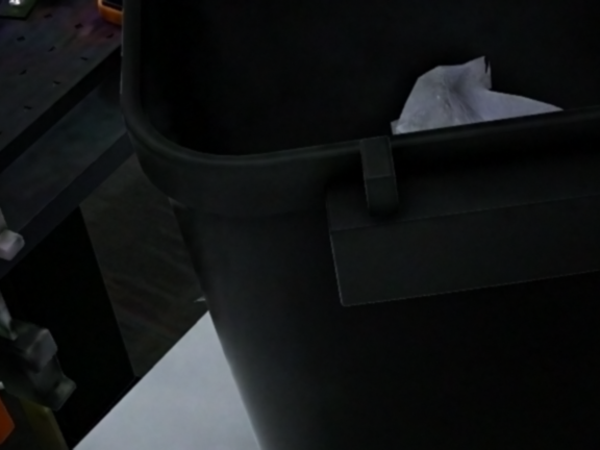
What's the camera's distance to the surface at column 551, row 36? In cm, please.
The z-distance from the camera to the surface at column 551, row 36 is 47cm.
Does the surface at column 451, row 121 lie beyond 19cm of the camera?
yep
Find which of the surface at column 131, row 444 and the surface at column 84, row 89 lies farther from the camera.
Of the surface at column 131, row 444 and the surface at column 84, row 89, the camera is farther from the surface at column 84, row 89.
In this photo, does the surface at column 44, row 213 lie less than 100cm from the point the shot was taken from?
yep
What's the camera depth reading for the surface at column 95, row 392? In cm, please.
The surface at column 95, row 392 sits 101cm from the camera.
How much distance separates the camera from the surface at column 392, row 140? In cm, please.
The range from the camera to the surface at column 392, row 140 is 34cm.
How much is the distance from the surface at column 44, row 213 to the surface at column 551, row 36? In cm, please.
Going straight from the surface at column 44, row 213 to the surface at column 551, row 36 covers 39cm.
